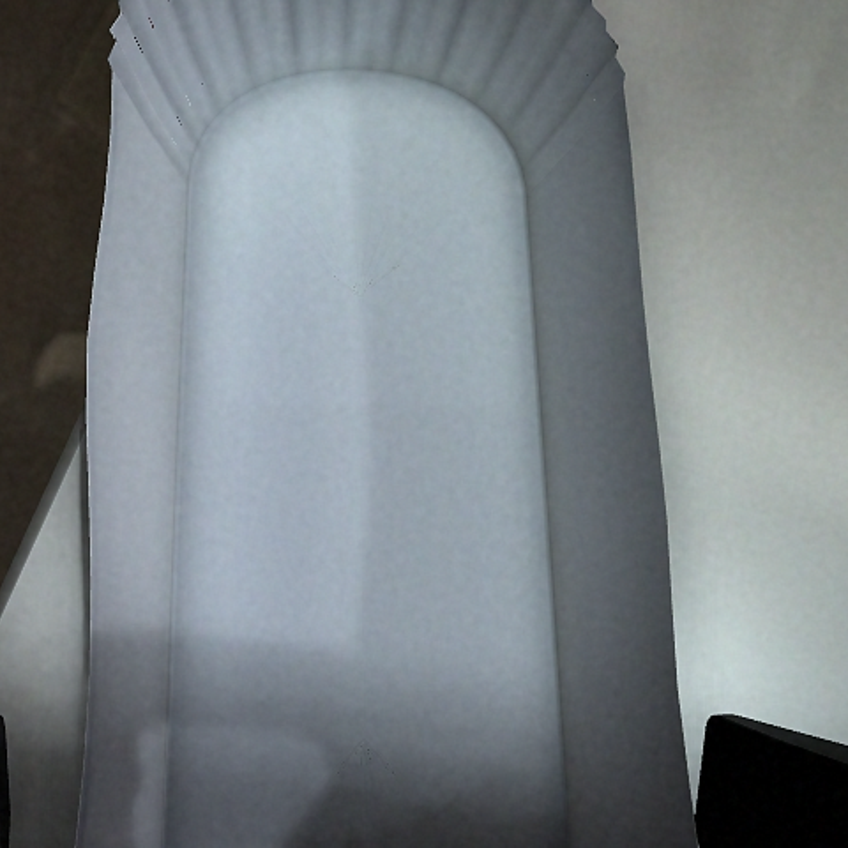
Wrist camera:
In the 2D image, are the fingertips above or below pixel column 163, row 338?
The fingertips appear below pixel column 163, row 338 in the 2D image.
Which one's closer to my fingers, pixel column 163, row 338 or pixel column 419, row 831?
Pixel column 419, row 831, it's closer.
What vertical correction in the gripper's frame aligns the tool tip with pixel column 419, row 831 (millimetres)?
Move the gripper 17mm down.
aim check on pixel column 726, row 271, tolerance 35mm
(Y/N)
N.
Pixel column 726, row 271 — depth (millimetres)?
It's about 183mm away.
